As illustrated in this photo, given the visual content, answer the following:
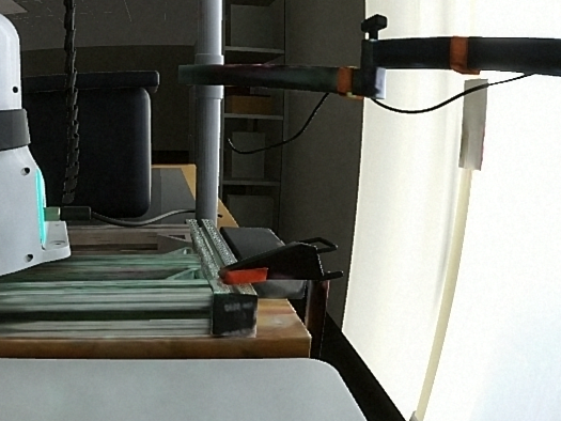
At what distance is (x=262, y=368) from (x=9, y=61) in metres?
0.332

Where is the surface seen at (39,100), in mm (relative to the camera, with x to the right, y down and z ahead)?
(-356, -181, 712)

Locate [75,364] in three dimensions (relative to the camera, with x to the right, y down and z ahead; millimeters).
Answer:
(-153, 115, 349)

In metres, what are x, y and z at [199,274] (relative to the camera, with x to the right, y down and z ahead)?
(-0.074, 0.058, 0.459)

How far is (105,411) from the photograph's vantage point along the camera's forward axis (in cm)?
29.3

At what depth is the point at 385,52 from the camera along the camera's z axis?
1.478ft

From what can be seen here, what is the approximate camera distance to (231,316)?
1.349 feet

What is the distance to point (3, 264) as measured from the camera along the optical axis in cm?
38.4

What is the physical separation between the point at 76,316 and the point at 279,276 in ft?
0.582

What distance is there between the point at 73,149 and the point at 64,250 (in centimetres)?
17.9

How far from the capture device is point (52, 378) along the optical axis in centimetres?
32.4

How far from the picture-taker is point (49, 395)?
30.2 centimetres

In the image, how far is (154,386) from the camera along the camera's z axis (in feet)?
1.092

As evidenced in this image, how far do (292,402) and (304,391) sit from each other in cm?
1.8

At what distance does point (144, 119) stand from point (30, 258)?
0.393 meters

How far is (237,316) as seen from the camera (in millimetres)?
412

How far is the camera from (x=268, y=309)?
1.582 feet
